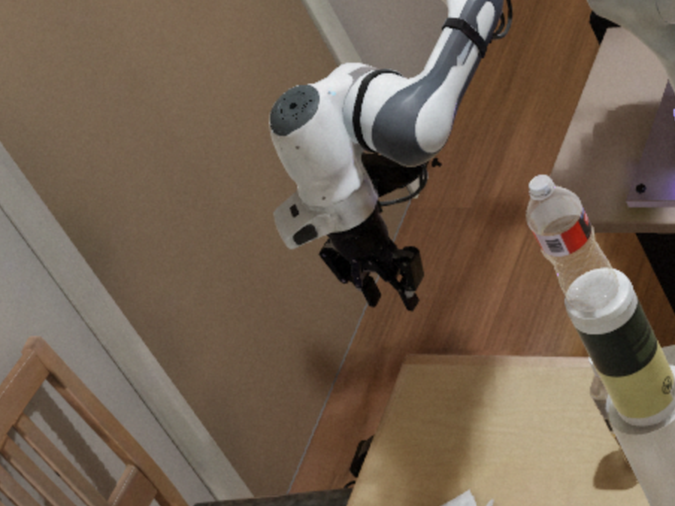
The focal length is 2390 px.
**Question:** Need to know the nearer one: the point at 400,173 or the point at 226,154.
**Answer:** The point at 400,173.

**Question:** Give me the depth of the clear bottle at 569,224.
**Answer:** 9.1 ft.

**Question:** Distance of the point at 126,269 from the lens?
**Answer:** 13.7 ft.

